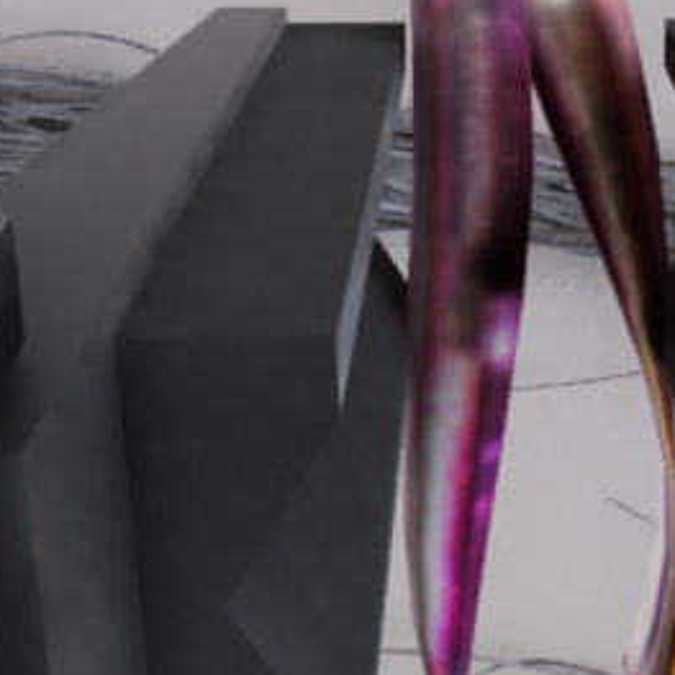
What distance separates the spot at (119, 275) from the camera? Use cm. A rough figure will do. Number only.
6
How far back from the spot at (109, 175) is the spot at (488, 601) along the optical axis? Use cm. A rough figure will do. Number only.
16
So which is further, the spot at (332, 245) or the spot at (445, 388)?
spot at (445, 388)
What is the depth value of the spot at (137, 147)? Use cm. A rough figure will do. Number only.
8
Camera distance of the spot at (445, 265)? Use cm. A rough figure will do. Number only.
10
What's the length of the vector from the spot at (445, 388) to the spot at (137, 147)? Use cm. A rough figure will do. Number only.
3
